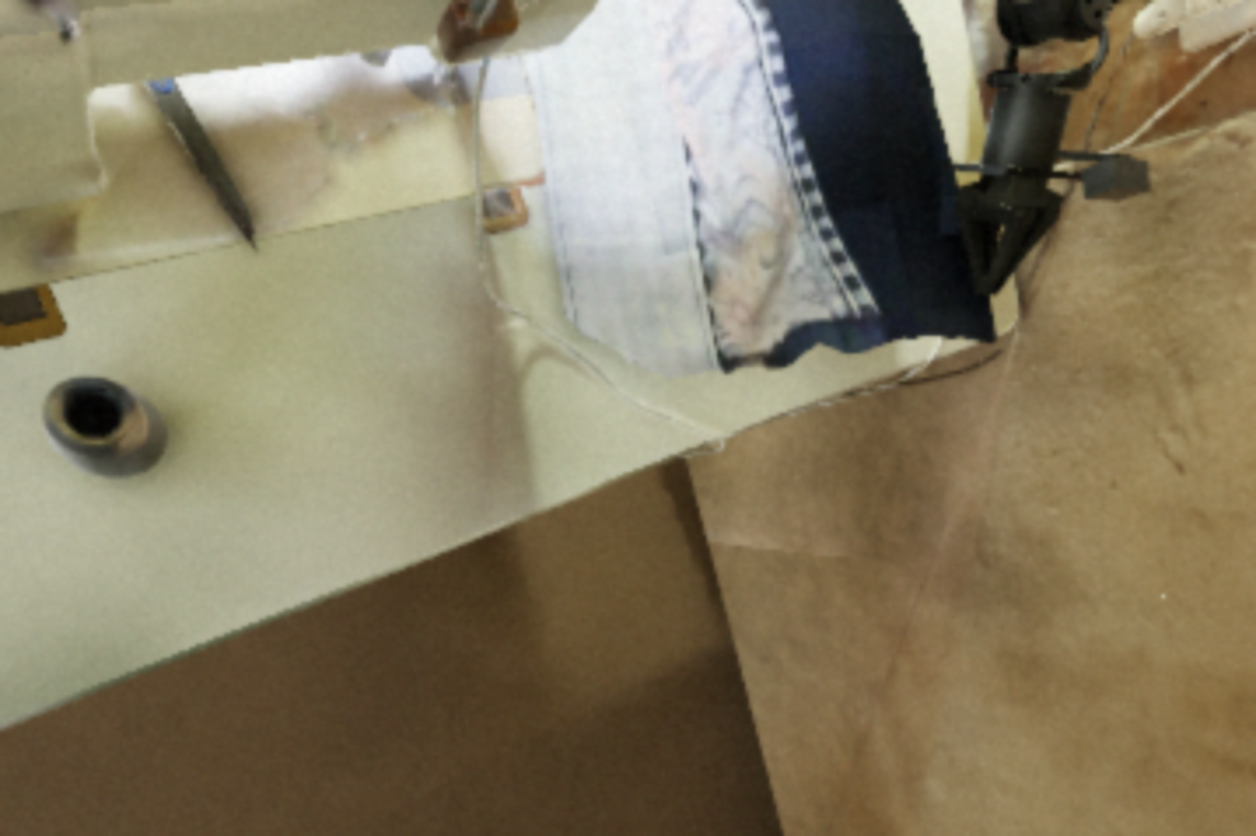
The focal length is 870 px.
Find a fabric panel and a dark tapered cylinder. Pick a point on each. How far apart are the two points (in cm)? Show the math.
Fabric panel: at (662, 197), depth ≈ 73.0 cm
Dark tapered cylinder: at (117, 442), depth ≈ 46.5 cm
Gap in the image plane ≈ 38.0 cm
Depth gap = 73.0 - 46.5 = 26.5 cm
Total distance = √(gap in the image plane² + depth gap²) = √(38.0² + 26.5²) = 46.3 cm
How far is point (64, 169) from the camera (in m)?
0.510
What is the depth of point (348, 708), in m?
1.424
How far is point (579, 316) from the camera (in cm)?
70.7
